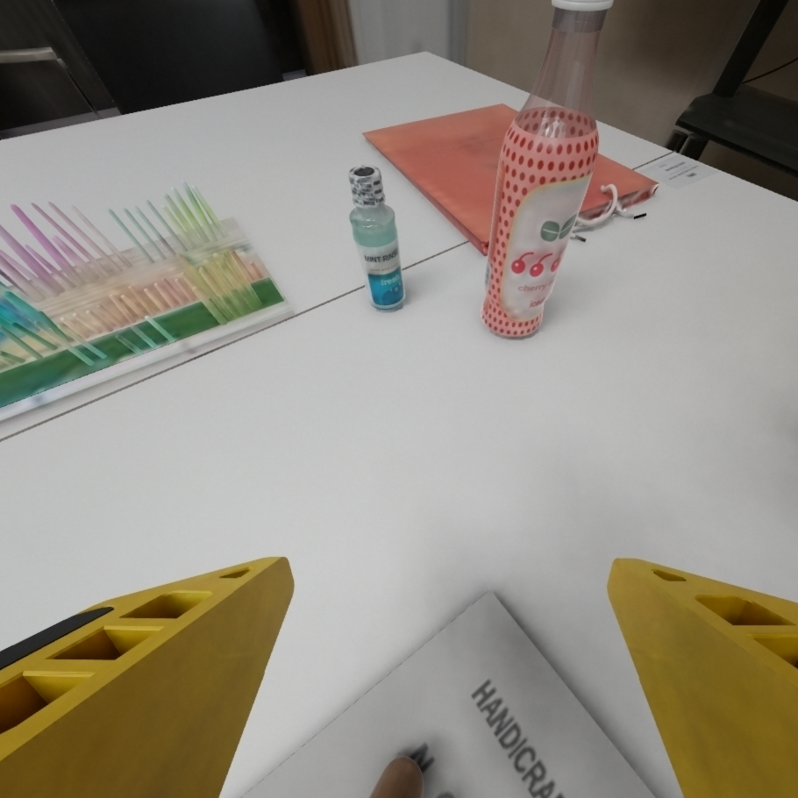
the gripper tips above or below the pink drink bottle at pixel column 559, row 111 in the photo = below
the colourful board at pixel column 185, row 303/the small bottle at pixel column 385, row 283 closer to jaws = the small bottle
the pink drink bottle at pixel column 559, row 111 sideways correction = 2.5 inches to the right
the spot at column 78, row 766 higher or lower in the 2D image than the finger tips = lower
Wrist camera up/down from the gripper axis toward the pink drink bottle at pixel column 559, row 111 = up
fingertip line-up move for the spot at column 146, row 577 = 8.1 inches to the left, 4.0 inches down
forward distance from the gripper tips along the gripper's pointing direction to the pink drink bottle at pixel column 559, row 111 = 6.8 inches
